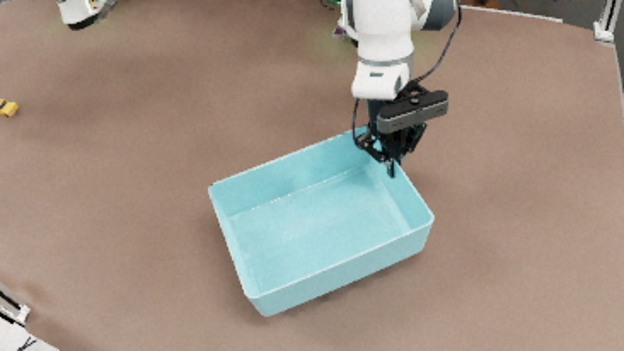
(1) With the gripper opened to 0.25 metres, will the light blue storage box fit between the fingers?
(a) No
(b) Yes
Solution: (a)
(2) Depth of the light blue storage box from the viewer?
(a) 0.40 metres
(b) 0.90 metres
(c) 0.26 metres
(d) 0.60 metres
Solution: (b)
